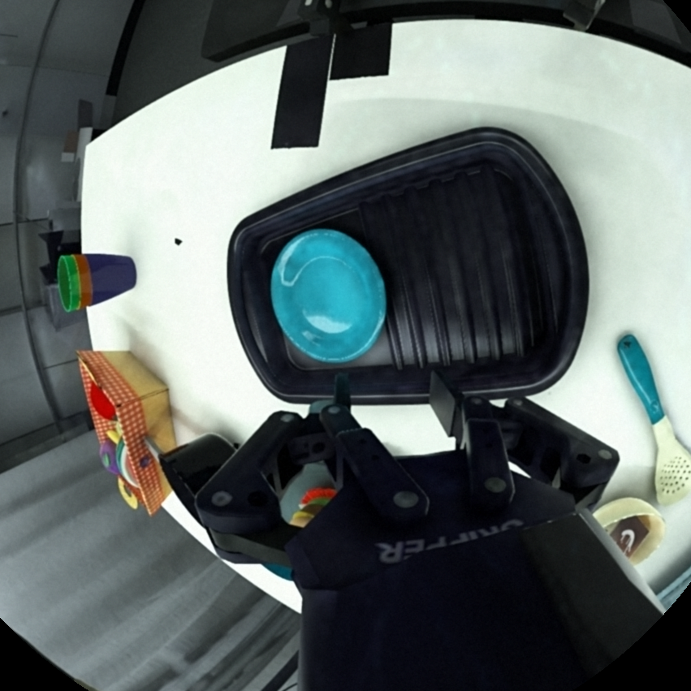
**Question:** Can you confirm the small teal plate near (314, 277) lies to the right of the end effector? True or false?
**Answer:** false

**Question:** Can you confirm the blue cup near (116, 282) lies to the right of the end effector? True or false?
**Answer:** false

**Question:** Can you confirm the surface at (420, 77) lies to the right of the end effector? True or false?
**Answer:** true

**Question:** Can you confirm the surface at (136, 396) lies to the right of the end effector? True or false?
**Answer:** false

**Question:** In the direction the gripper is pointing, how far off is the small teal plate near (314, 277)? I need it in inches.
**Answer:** About 3 inches, forward only.

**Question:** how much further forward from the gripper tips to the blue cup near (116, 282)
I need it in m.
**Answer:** Still 0.21 metres.

